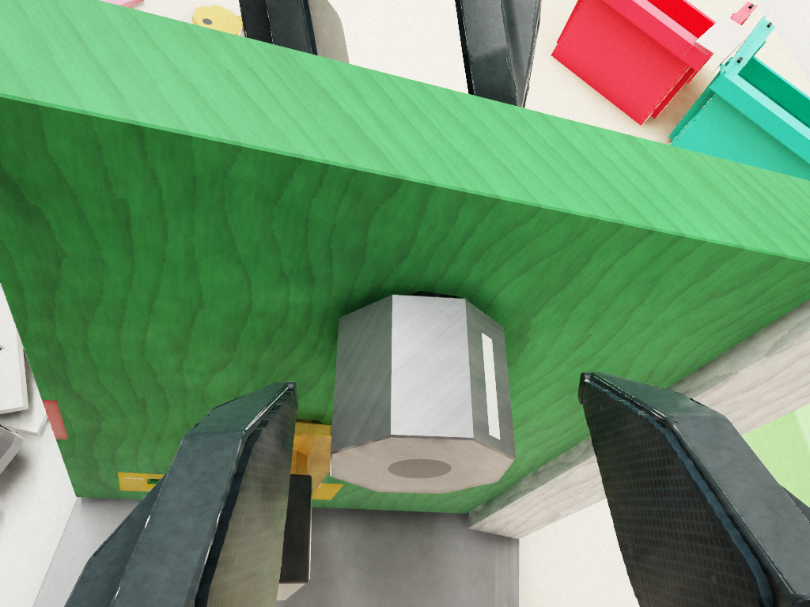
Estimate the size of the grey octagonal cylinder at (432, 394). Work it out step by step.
Physical size: about 2.8 cm
Edges: (334, 390), (510, 398)
Size in pixels = sqrt((510 - 334)^2 + (398 - 390)^2) = 176 px
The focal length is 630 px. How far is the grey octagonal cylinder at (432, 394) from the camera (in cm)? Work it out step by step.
Distance = focal length * physical size / size in pixels = 630 * 2.8 / 176 = 10.0 cm
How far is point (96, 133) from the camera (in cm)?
7.2
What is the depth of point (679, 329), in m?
0.118
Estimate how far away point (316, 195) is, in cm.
8.2
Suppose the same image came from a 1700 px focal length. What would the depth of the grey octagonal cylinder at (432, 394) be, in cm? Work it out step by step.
Distance = focal length * physical size / size in pixels = 1700 * 2.8 / 176 = 27.0 cm
